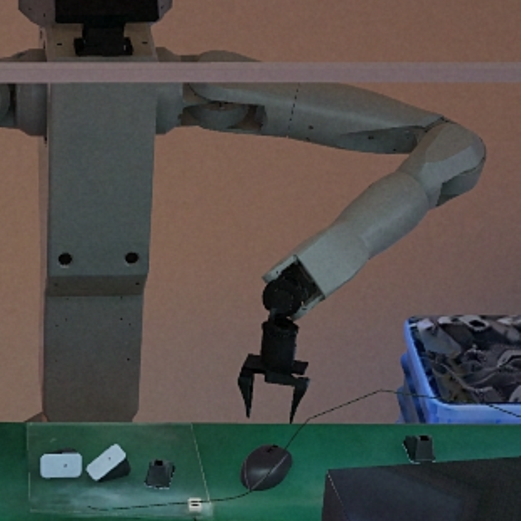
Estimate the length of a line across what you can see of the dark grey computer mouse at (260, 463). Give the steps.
Physical size ≈ 7.3 cm
Opposite edges: (249, 452), (279, 482)
Size in the image = √((279 − 249)² + (482 − 452)²) = 42 px
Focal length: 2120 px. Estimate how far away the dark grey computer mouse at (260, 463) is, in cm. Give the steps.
Distance = focal length × physical size / size in the image = 2120 × 7.3 / 42 = 368.5 cm
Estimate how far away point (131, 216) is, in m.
3.761
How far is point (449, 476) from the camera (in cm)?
297.4
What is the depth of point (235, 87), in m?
3.714
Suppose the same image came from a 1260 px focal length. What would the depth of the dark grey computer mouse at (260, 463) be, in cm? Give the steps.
Distance = focal length × physical size / size in the image = 1260 × 7.3 / 42 = 219.0 cm
